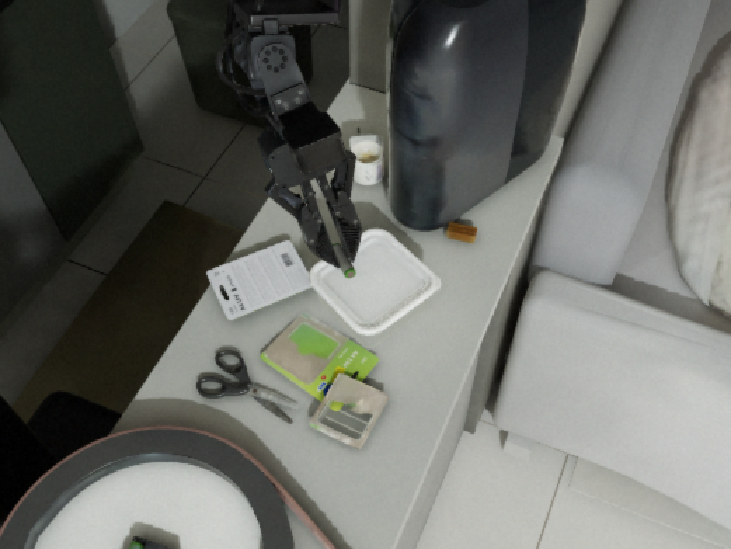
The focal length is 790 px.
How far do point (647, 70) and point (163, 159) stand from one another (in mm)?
1603

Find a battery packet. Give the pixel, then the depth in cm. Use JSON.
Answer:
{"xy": [250, 282], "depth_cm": 99.5}

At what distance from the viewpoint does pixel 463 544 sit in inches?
72.36

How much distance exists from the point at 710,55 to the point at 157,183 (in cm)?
165.2

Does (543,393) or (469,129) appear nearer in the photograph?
(469,129)

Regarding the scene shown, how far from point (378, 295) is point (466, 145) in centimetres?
21.0

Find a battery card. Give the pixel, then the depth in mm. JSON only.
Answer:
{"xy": [313, 354], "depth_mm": 945}

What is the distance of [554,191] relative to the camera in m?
1.414

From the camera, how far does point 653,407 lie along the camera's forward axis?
1.601 m

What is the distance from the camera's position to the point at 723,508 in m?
1.752

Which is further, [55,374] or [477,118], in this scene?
[55,374]

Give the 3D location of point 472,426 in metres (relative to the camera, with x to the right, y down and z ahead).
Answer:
(0.268, 0.381, 1.967)

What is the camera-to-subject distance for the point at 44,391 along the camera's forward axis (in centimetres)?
208.8

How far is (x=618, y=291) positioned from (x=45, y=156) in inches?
56.88

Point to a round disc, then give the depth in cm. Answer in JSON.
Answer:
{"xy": [163, 478], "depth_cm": 84.9}

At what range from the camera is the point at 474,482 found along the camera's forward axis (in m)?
1.926

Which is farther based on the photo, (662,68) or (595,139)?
(662,68)

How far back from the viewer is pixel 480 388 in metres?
1.800

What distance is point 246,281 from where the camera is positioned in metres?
0.997

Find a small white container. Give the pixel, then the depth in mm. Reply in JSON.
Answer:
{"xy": [366, 173], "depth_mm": 1087}

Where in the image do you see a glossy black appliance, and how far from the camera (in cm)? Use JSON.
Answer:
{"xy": [510, 23], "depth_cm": 86.7}

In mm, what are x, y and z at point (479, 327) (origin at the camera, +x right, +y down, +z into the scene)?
(140, 66, 970)
